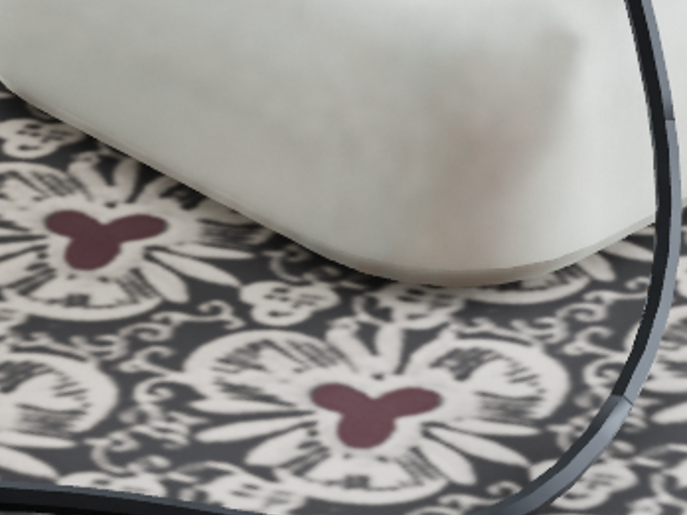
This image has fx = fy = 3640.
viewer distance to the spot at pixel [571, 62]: 42.6 centimetres
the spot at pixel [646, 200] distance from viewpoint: 44.2 centimetres
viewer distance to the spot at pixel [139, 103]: 45.1 centimetres
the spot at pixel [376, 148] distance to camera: 42.6 centimetres
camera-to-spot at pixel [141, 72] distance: 44.9 centimetres
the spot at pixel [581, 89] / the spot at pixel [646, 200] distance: 2.1 centimetres
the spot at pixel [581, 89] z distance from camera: 42.7 centimetres
